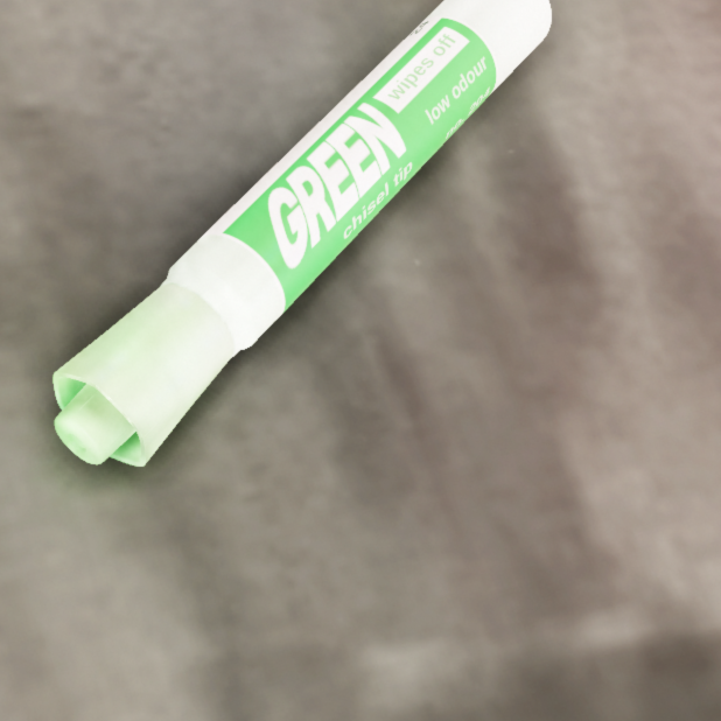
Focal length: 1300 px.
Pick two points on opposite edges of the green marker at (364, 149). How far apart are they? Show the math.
Actual span ≈ 1.8 cm
Endpoints: (327, 113), (402, 187)
Apparent span = √((402 - 327)² + (187 - 113)²) = 105 px
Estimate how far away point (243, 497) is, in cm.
20.4
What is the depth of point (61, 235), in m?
0.217
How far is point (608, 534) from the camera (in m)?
0.214
